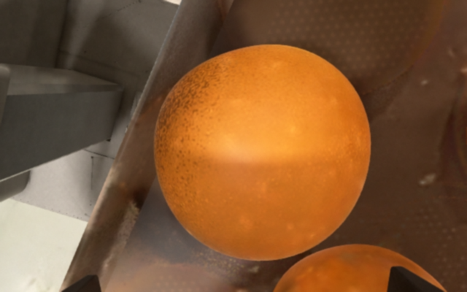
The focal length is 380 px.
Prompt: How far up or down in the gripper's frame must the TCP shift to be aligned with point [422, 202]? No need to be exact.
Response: Down by 3 cm

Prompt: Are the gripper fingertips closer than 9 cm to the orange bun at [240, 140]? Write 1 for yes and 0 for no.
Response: 1

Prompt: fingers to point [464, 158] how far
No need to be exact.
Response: 16 cm

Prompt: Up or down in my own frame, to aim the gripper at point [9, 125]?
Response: Down

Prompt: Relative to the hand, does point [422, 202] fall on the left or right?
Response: Right

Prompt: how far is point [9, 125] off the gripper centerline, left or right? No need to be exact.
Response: Left by 26 cm

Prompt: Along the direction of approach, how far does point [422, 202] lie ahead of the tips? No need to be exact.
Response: 10 cm

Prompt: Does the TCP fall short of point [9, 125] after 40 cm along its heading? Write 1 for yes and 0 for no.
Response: 0

